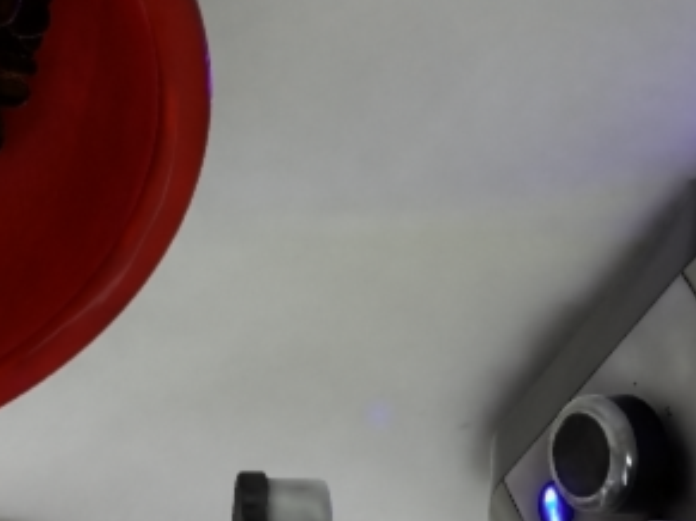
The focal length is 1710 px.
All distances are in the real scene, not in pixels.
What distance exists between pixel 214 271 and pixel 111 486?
0.278 ft

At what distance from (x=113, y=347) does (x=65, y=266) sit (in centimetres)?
12.0

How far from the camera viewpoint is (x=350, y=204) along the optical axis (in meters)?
0.385

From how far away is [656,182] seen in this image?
1.335ft

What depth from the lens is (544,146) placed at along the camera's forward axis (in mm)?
387

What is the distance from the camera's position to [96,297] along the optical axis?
0.915 ft

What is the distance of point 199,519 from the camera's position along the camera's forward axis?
1.535 ft

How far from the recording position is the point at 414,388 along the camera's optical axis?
446 millimetres

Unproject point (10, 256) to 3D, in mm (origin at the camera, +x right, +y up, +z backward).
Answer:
(-58, 0, -293)

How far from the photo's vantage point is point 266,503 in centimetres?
11.8

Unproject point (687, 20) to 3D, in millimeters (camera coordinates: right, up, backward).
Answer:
(71, 51, -368)

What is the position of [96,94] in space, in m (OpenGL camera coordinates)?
(-0.041, 0.027, -0.275)

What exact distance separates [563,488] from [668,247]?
0.060 meters

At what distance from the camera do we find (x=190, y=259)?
0.385 metres

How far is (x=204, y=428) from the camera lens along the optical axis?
17.18 inches

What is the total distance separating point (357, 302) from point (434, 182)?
0.041m
